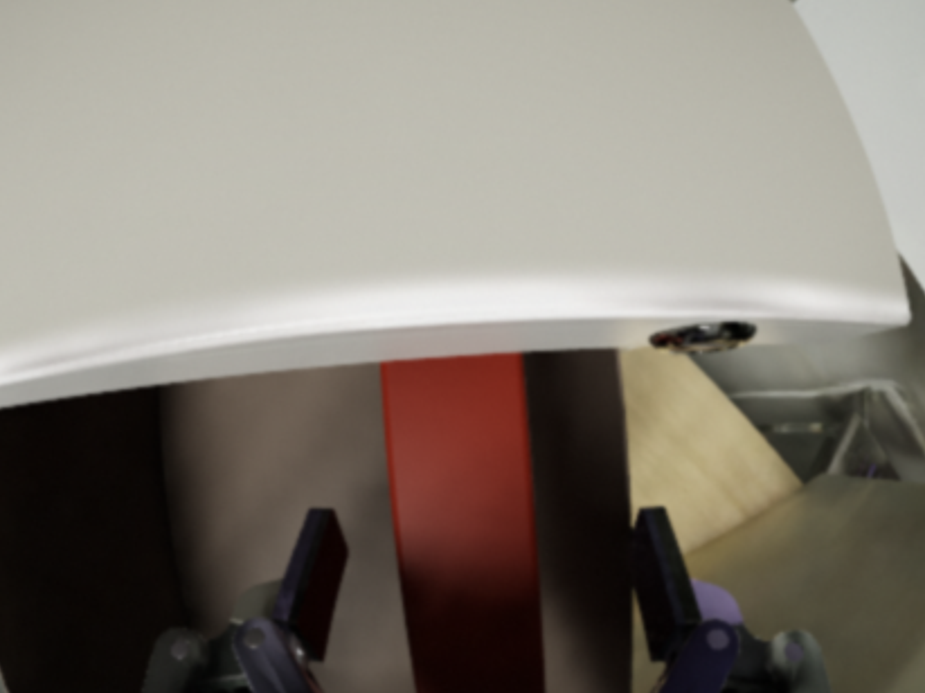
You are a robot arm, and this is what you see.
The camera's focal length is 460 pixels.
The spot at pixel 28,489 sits 17 centimeters from the camera.
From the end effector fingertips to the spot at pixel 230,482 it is 30 centimeters.
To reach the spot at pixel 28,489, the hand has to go left.
